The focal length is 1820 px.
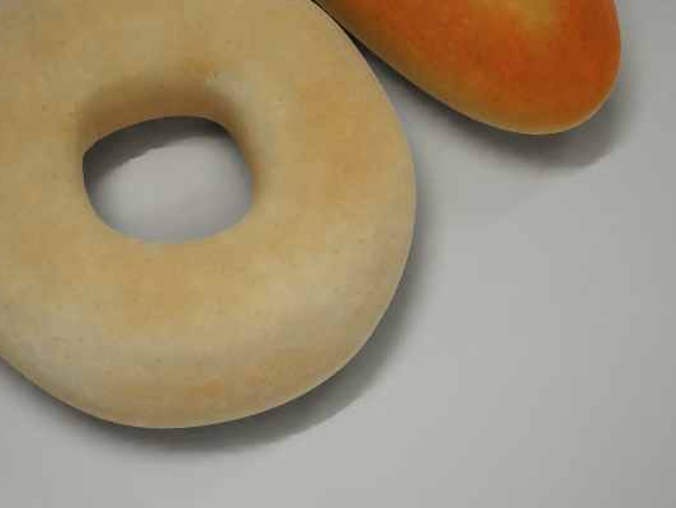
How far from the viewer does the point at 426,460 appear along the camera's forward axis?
0.388 metres

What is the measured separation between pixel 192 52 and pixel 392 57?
4.8cm

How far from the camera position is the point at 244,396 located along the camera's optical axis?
368 mm

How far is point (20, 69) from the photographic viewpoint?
1.257 feet

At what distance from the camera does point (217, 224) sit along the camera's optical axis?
1.328 ft

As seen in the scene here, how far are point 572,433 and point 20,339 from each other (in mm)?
120

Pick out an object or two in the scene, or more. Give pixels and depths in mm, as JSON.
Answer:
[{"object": "tan ring bagel", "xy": [222, 328], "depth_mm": 365}]

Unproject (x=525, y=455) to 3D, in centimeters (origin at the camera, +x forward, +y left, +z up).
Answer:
(39.1, -4.0, -4.3)

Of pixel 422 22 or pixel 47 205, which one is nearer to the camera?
pixel 47 205

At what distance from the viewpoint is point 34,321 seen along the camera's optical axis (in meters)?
0.364

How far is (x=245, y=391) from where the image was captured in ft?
1.206

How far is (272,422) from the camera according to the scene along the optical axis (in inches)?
15.24

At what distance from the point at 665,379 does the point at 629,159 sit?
55 millimetres

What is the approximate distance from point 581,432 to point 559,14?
0.300 feet

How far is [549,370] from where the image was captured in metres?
0.400

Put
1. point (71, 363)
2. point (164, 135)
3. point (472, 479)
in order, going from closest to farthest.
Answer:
point (71, 363) < point (472, 479) < point (164, 135)

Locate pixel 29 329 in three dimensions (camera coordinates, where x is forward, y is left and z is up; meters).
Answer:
(0.364, 0.062, -0.015)

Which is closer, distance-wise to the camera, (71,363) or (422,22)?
(71,363)
